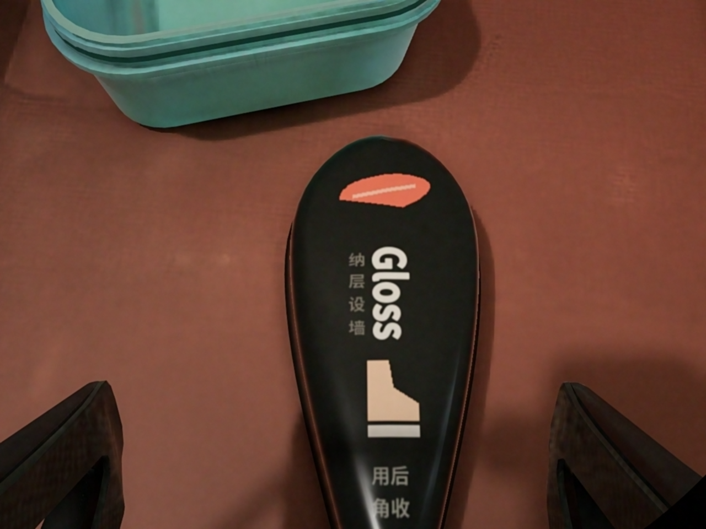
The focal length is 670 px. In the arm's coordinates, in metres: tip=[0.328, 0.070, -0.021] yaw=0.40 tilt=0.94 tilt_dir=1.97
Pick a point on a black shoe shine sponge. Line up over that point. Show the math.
Black shoe shine sponge: at (405, 345)
Where the gripper would land: (338, 446)
Gap right in the picture: about 0.016 m
Gap up in the picture: about 0.023 m
Picture right, in the arm's axes = (cos(yaw), sin(yaw)) = (cos(0.40), sin(0.40)) = (0.921, 0.389)
Picture up, in the arm's axes = (-sin(yaw), cos(yaw)) = (-0.389, 0.921)
Move = gap right * picture right + gap up * picture up = 0.016 * (0.921, 0.389) + 0.023 * (-0.389, 0.921) = (0.006, 0.027) m
New position = tip + move = (0.328, 0.070) + (0.006, 0.027) = (0.334, 0.097) m
Distance to move = sqrt(0.006^2 + 0.027^2) = 0.028 m
Lined up before moving (within 0.02 m)? 0.028 >= 0.02, so no
